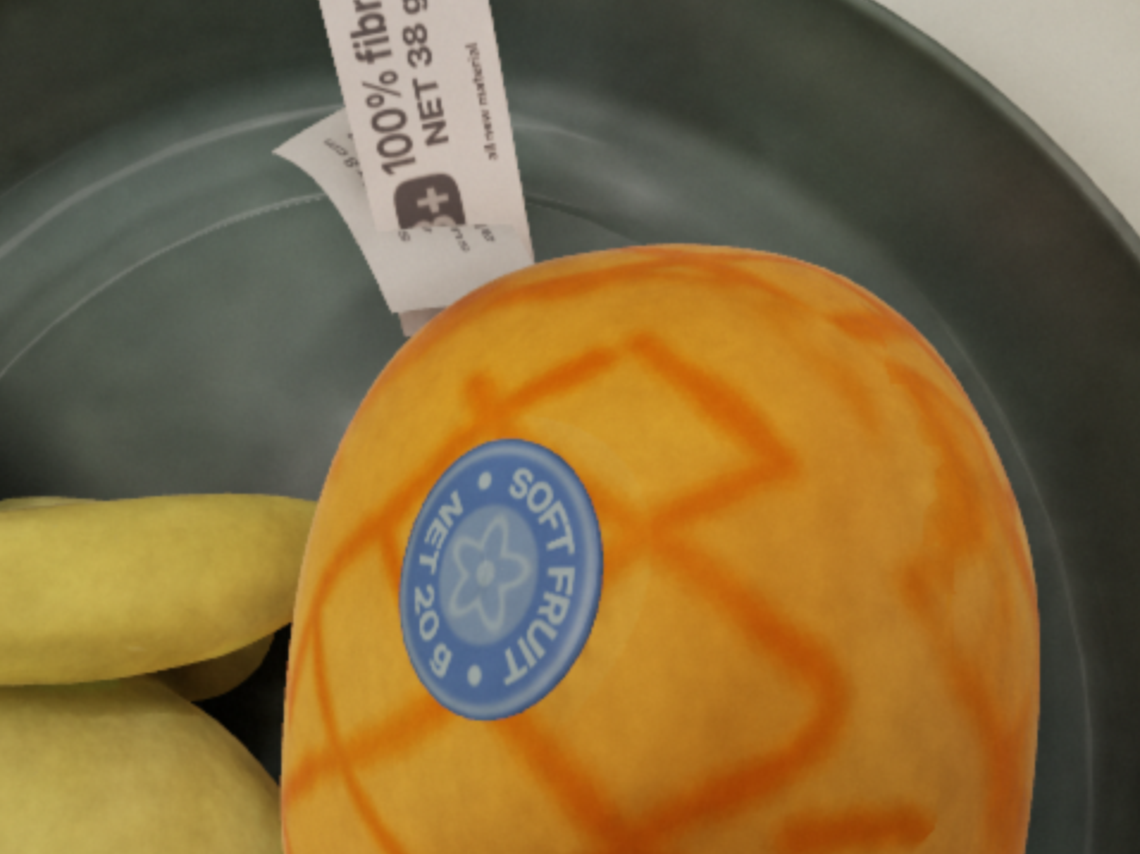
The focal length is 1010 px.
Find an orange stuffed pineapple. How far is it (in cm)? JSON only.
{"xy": [728, 497], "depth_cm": 8.2}
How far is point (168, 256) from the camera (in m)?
0.171
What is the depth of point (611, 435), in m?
0.087
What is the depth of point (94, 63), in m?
0.164
